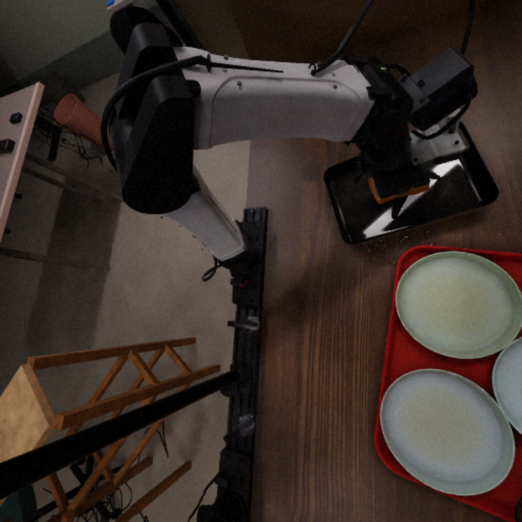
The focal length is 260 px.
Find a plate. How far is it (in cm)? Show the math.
Position in the image: (460, 288)
Edges: (458, 252), (458, 358)
Size in pixels = 358 - 252 = 106 px
True size ≈ 18.5 cm
Distance = focal length × true size / size in pixels = 260 × 18.5 / 106 = 45.4 cm
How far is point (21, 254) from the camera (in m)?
1.423
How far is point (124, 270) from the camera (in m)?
1.847
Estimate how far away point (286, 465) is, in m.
0.524
